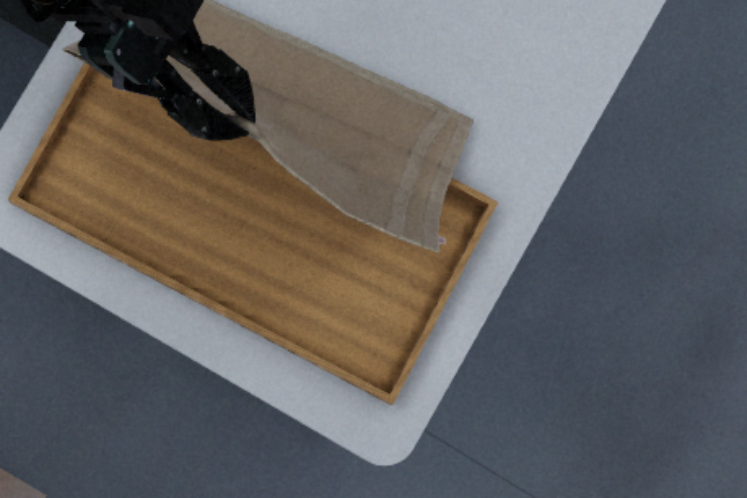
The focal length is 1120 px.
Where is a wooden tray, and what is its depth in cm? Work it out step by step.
Location: (441, 303)
Edges: (388, 403), (493, 202)
Span in pixels = √((493 − 388)² + (403 − 202)²) = 227 px
Real span ≈ 25.8 cm
Depth = focal length × real span / span in pixels = 1120 × 25.8 / 227 = 127.3 cm
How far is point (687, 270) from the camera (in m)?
2.108
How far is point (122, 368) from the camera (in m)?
2.053
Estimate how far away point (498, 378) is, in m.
2.079
